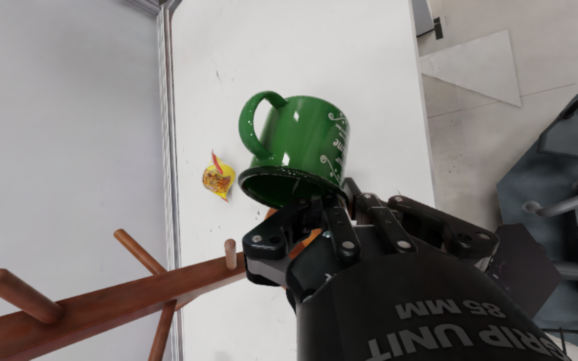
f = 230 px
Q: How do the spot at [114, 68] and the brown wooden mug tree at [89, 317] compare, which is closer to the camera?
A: brown wooden mug tree at [89, 317]
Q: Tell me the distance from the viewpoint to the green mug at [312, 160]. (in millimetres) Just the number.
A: 159
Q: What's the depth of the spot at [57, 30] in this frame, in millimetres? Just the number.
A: 633
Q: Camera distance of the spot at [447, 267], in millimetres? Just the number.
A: 66
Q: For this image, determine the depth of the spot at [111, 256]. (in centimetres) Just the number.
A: 66.6
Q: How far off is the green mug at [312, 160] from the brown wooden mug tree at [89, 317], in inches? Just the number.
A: 7.1
